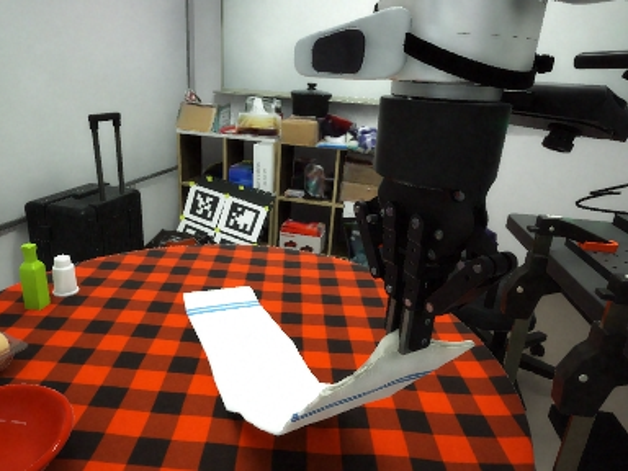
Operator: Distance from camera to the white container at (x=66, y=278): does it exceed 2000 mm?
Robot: no
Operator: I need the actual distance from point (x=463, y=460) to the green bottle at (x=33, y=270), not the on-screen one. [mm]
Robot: 715 mm
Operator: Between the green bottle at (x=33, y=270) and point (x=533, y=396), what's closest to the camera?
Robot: the green bottle at (x=33, y=270)
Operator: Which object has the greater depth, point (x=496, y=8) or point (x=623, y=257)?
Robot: point (x=623, y=257)
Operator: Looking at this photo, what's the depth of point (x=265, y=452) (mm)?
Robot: 507 mm
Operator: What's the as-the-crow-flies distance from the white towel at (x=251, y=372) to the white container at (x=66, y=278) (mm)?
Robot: 422 mm
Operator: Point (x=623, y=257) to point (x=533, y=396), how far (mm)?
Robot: 1436 mm
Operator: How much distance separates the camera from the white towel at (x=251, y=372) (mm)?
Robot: 635 mm
